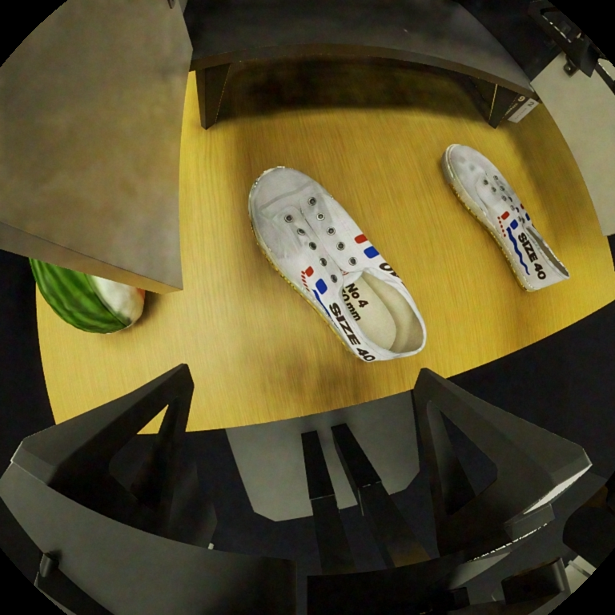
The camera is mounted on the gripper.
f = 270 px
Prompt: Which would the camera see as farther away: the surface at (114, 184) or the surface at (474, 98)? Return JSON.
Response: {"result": "surface at (474, 98)"}

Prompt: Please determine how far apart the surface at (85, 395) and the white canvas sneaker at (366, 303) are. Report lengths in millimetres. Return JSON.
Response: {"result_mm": 390}

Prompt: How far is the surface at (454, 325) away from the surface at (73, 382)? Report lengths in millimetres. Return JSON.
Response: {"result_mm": 528}

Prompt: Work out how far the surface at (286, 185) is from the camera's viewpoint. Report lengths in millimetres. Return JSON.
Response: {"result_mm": 258}

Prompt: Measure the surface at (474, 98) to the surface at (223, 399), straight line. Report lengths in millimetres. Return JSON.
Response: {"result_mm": 686}

